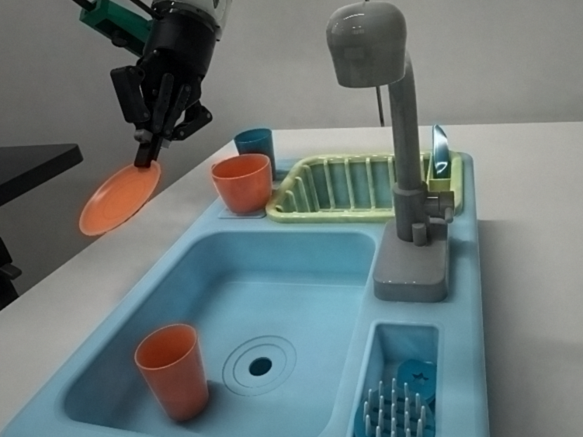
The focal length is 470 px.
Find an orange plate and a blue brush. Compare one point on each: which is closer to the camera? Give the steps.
Orange plate: at (119, 199), depth: about 49.5 cm
Blue brush: at (405, 419), depth: about 22.3 cm
Depths: 22.3 < 49.5
Closer to the camera: blue brush
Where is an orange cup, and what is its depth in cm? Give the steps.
Location: (175, 389)
Edges: (156, 330), (201, 409)
Size in pixels = sqrt((201 - 156)^2 + (409 - 330)^2) = 91 px
True size: about 6.3 cm
Distance from the camera = focal length * true size / size in pixels = 470 * 6.3 / 91 = 32.5 cm
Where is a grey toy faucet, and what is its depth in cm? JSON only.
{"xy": [425, 244], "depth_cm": 34.1}
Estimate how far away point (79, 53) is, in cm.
110.9
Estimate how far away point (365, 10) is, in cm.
18.2
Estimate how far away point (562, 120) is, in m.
0.82
